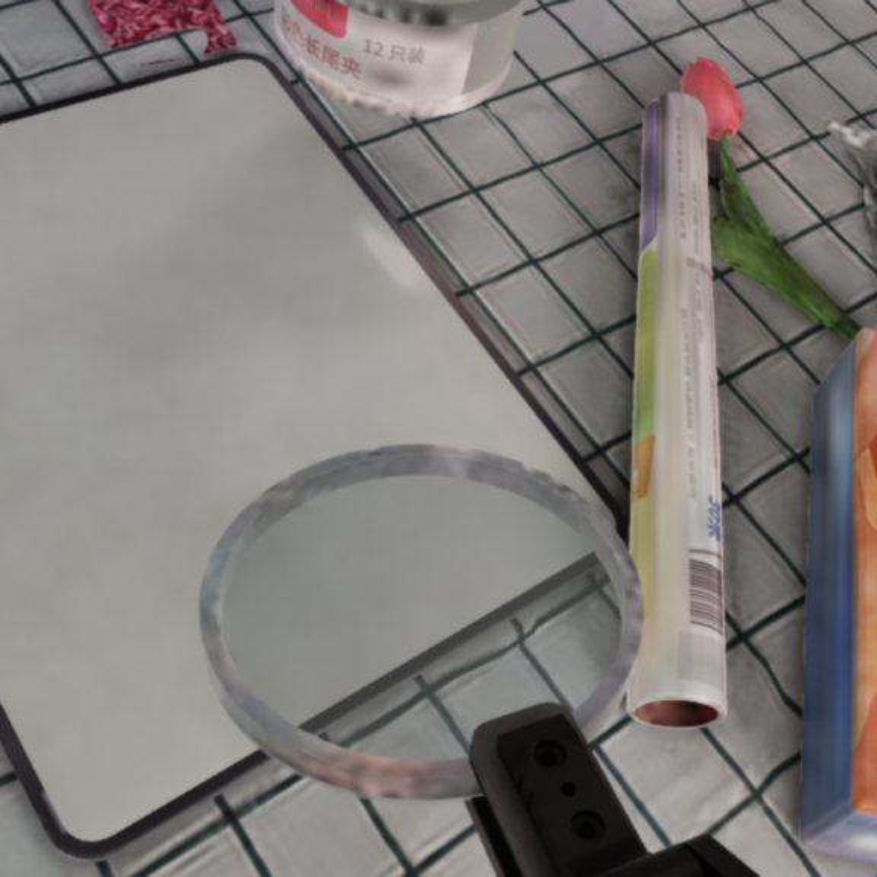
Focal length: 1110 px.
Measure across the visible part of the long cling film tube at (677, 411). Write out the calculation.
True size ≈ 3.4 cm
Endpoints: (633, 411), (718, 411)
Size in the image = 718 − 633 = 85 px
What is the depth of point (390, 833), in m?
0.361
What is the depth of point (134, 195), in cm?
46.5
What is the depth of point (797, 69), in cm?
62.2
